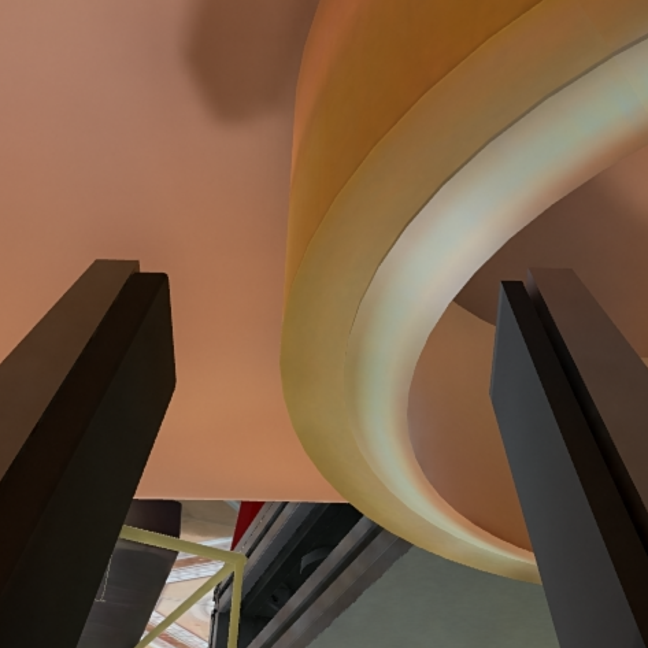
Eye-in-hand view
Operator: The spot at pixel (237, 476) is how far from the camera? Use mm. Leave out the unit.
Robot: 156
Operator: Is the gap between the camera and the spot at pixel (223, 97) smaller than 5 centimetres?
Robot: No
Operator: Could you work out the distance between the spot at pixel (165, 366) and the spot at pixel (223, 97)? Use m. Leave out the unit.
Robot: 0.028
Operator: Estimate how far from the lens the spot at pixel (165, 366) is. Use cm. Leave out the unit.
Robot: 7.9
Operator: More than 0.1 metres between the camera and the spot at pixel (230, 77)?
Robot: No
